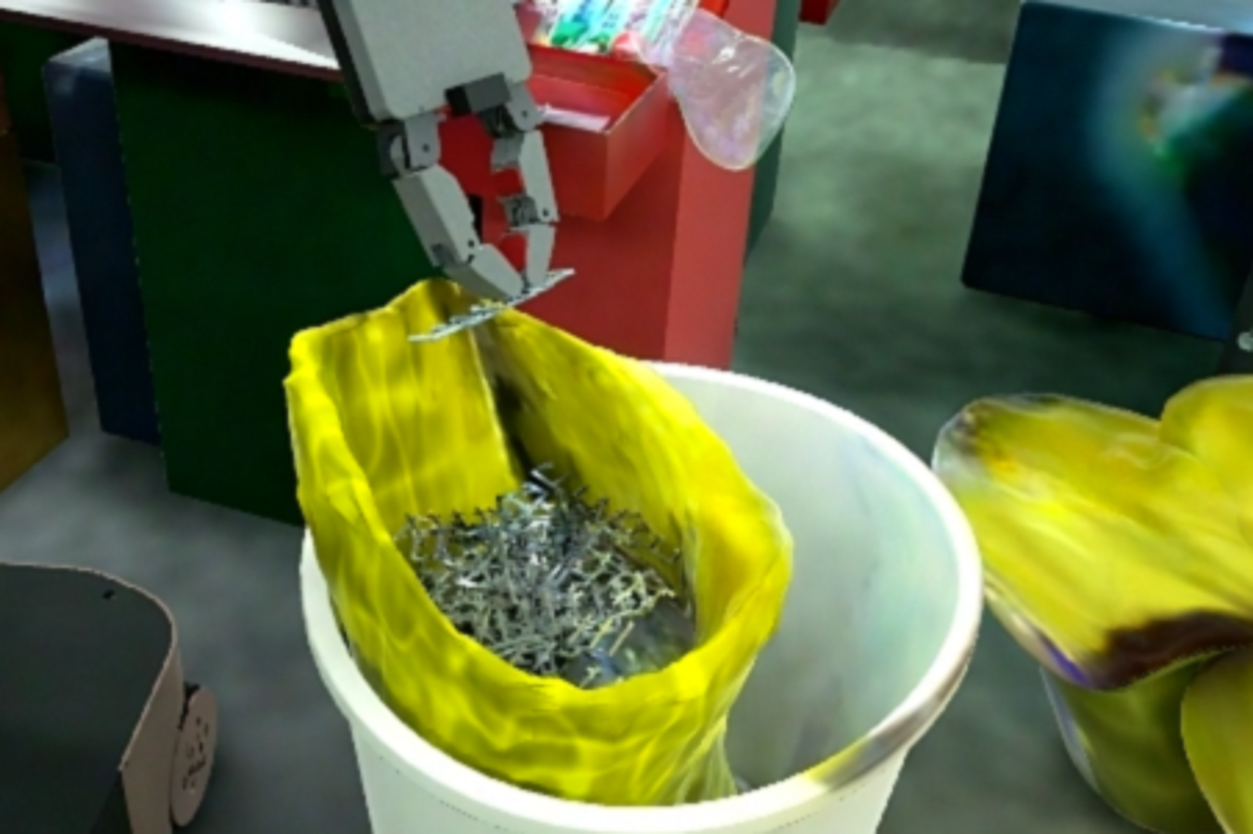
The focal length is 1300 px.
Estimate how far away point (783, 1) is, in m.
2.324
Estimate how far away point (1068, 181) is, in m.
2.373
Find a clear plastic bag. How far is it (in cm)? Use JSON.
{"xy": [747, 106], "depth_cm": 121.7}
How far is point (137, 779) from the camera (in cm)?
119.0
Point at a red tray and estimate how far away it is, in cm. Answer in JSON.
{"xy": [614, 153], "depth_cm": 118.1}
